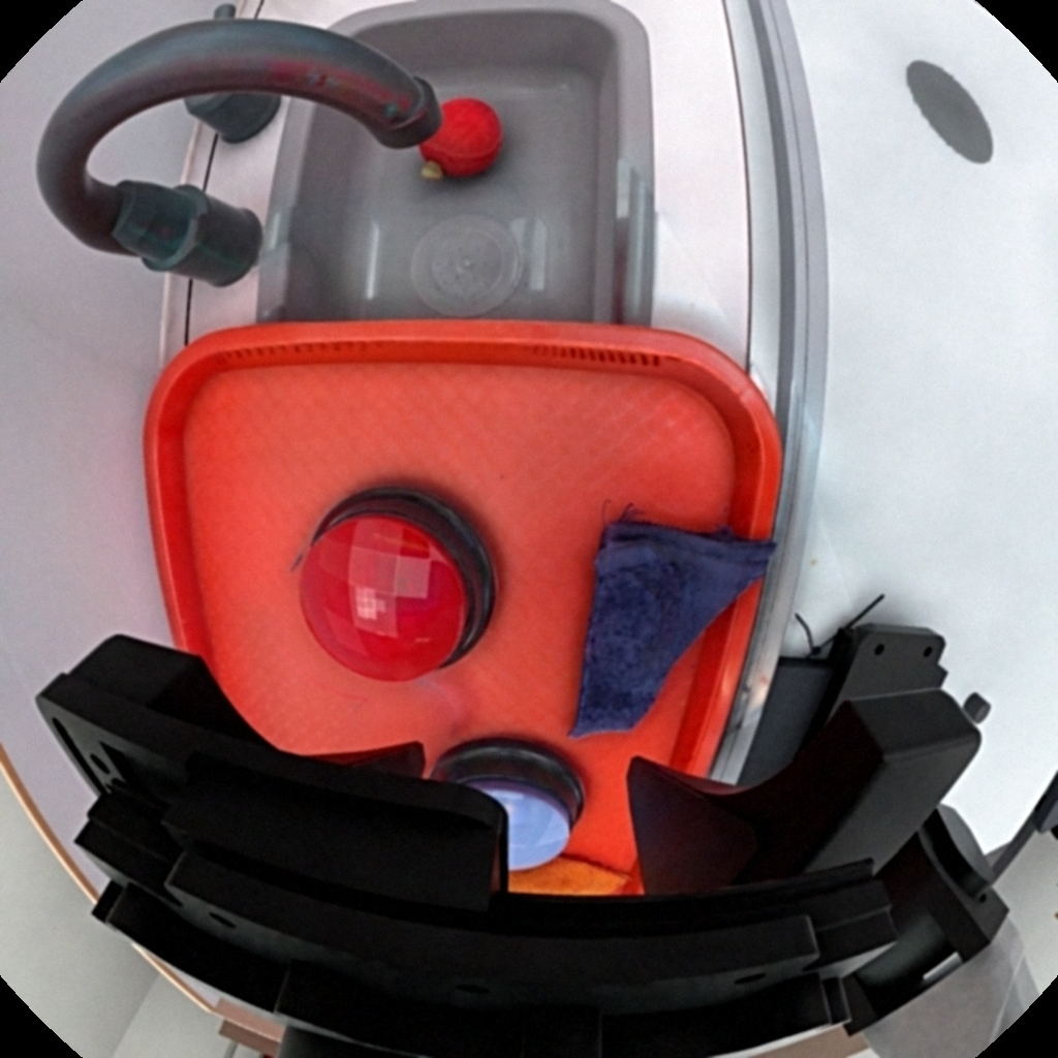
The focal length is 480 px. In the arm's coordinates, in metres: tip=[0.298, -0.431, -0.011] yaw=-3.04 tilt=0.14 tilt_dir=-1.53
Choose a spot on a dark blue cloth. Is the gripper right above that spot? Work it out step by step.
Dark blue cloth: pixel (690, 588)
Going straight down, the gripper lands at: (534, 654)
Error right in the image ≈ 0.061 m
Error up in the image ≈ 0.046 m
Image right, in the arm's axes = (cos(yaw), sin(yaw)) = (cos(-3.04), sin(-3.04)) = (-0.995, -0.101)
Image up, in the arm's axes = (-sin(yaw), cos(yaw)) = (0.101, -0.995)
Move = error right × image right + error up × image up = 0.061 × (-0.995, -0.101) + 0.046 × (0.101, -0.995) = (-0.056, -0.052) m
Goal = tip + move = (0.298, -0.431) + (-0.056, -0.052) = (0.242, -0.483) m
Length of the move = √((-0.056)² + (-0.052)²) = 0.076 m
Lined up (within 0.02 m)? 0.076 ≥ 0.02, so no
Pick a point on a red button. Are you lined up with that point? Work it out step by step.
Red button: pixel (399, 548)
Going straight down, the gripper lands at: (534, 654)
Error right in the image ≈ -0.050 m
Error up in the image ≈ 0.059 m
Image right, in the arm's axes = (cos(yaw), sin(yaw)) = (cos(-3.04), sin(-3.04)) = (-0.995, -0.101)
Image up, in the arm's axes = (-sin(yaw), cos(yaw)) = (0.101, -0.995)
Move = error right × image right + error up × image up = -0.050 × (-0.995, -0.101) + 0.059 × (0.101, -0.995) = (0.056, -0.054) m
Goal = tip + move = (0.298, -0.431) + (0.056, -0.054) = (0.354, -0.485) m
Length of the move = √(0.056² + (-0.054)²) = 0.078 m
Lined up (within 0.02 m)? 0.078 ≥ 0.02, so no
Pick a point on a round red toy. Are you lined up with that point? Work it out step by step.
Round red toy: pixel (472, 120)
Going straight down, the gripper lands at: (534, 654)
Error right in the image ≈ -0.043 m
Error up in the image ≈ 0.262 m
Image right, in the arm's axes = (cos(yaw), sin(yaw)) = (cos(-3.04), sin(-3.04)) = (-0.995, -0.101)
Image up, in the arm's axes = (-sin(yaw), cos(yaw)) = (0.101, -0.995)
Move = error right × image right + error up × image up = -0.043 × (-0.995, -0.101) + 0.262 × (0.101, -0.995) = (0.069, -0.256) m
Goal = tip + move = (0.298, -0.431) + (0.069, -0.256) = (0.367, -0.687) m
Length of the move = √(0.069² + (-0.256)²) = 0.265 m
Lined up (within 0.02 m)? 0.265 ≥ 0.02, so no
